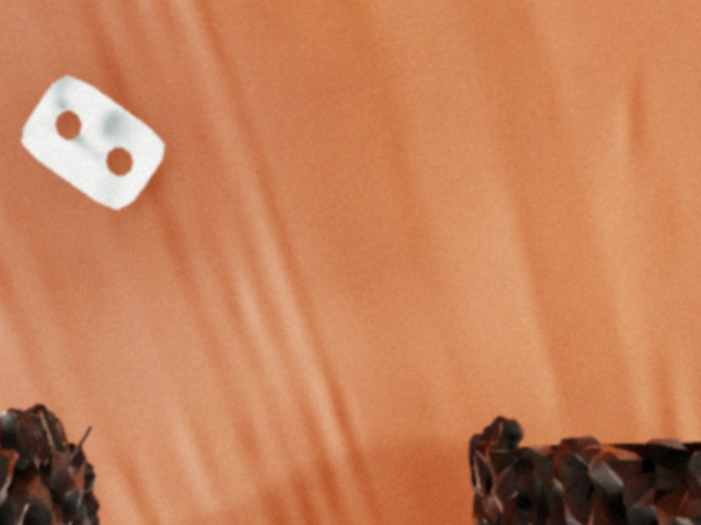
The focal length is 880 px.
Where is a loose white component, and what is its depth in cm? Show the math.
Location: (57, 153)
Edge pixels: (37, 104), (147, 181)
Size in pixels = √((147 - 37)² + (181 - 104)²) = 134 px
True size ≈ 1.8 cm
Distance = focal length · true size / size in pixels = 880 · 1.8 / 134 = 11.8 cm
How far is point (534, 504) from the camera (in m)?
0.063
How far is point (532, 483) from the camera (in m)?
0.064
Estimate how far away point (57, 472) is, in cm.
7.0
